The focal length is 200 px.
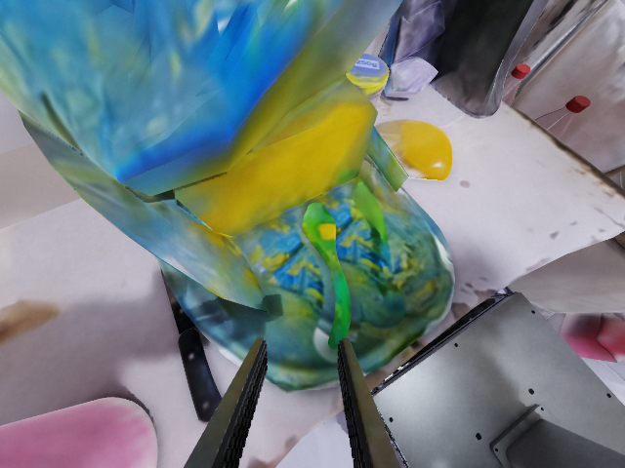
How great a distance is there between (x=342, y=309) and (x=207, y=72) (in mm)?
206

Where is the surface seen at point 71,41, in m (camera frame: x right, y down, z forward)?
(-0.107, -0.086, 0.091)

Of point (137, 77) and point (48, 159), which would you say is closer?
point (137, 77)

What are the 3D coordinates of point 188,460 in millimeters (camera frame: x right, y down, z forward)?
(-40, 73, 66)

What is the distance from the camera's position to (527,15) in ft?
1.08

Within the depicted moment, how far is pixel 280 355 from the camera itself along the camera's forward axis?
0.717 feet

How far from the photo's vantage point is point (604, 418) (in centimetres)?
51.0

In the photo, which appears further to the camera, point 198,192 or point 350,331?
point 350,331

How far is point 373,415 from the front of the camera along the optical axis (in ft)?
0.27

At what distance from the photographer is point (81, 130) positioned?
0.336 ft

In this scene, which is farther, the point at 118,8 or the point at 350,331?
the point at 350,331

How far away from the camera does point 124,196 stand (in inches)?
6.34

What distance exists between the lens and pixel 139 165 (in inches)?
3.54

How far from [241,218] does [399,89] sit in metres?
0.34

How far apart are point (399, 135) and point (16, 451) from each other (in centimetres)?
46.0

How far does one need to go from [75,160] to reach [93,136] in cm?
7.1

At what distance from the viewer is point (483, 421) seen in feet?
1.67
